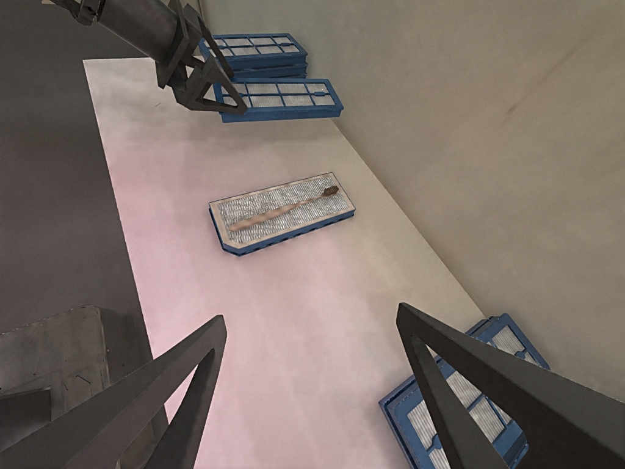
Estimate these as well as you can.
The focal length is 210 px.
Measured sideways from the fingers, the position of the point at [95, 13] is 19.8 cm left.
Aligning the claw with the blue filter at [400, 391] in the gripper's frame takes 9.9 cm right and 16.6 cm down.
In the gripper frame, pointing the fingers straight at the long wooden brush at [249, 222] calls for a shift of 7.2 cm left and 1.2 cm down.
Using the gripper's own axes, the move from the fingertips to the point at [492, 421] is 19.1 cm right, 18.4 cm down and 3.4 cm forward.
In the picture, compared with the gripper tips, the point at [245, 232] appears higher.
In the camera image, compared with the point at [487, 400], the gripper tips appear higher.
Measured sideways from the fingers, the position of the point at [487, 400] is 19.1 cm right.
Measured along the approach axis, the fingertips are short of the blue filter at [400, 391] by 5.7 cm.
